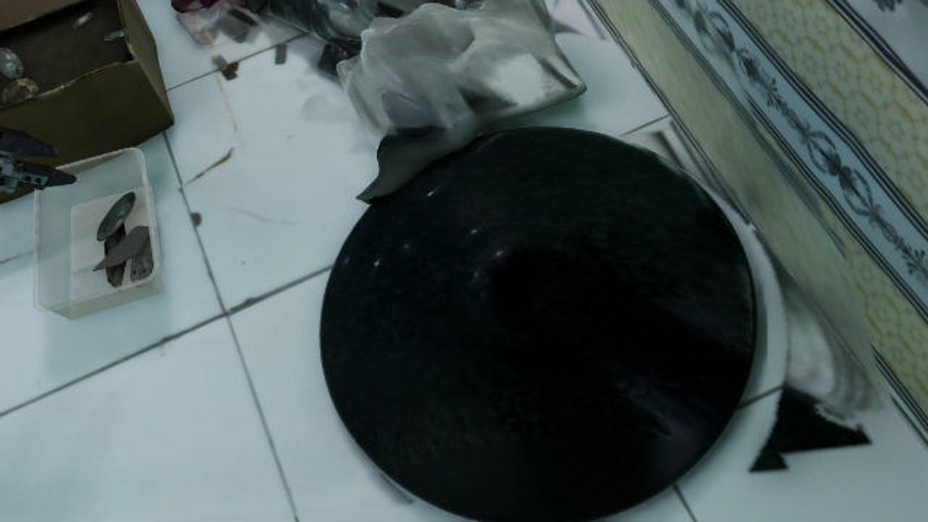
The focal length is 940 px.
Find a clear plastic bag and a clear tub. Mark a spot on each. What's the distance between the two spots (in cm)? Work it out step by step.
Clear plastic bag: pixel (429, 105), depth ≈ 99.8 cm
Clear tub: pixel (60, 242), depth ≈ 102.1 cm
Offset in the image plane ≈ 42.9 cm
Depth offset = 102.1 − 99.8 = 2.3 cm
Distance = √(offset in the image plane² + depth offset²) = √(42.9² + 2.3²) = 43.0 cm
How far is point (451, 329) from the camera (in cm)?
88.4
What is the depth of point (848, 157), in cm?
75.6
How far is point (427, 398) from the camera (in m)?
0.861
